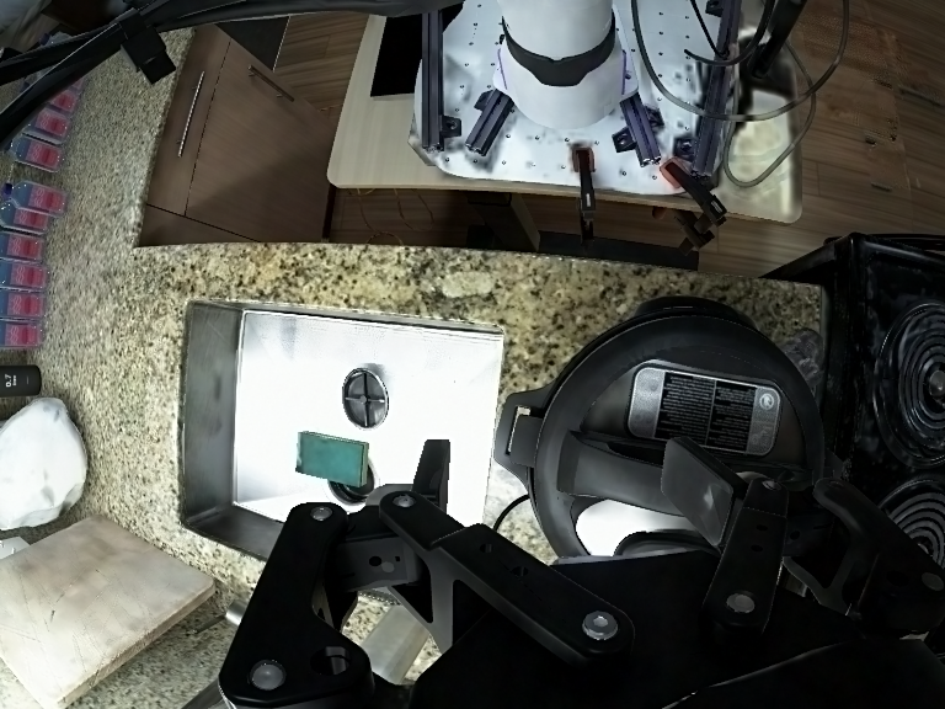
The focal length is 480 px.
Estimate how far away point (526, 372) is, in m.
0.551
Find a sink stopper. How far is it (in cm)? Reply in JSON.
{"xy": [362, 384], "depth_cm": 75.3}
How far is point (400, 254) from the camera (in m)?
0.588
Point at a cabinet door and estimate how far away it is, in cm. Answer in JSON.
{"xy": [246, 182], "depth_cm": 104.6}
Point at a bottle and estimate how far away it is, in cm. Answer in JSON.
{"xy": [14, 385], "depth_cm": 71.9}
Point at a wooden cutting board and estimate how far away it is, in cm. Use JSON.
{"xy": [79, 616], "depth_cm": 46.3}
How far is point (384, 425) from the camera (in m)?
0.759
